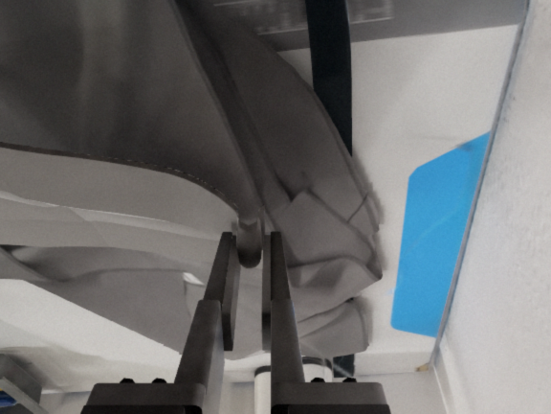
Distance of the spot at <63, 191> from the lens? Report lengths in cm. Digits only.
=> 20.5
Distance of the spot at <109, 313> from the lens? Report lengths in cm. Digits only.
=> 52.3
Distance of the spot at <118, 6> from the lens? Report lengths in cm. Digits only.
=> 21.9
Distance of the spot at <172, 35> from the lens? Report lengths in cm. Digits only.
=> 25.6
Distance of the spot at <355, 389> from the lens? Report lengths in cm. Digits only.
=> 10.2
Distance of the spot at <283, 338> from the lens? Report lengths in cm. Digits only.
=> 12.1
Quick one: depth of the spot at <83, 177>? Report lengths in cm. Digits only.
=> 19.4
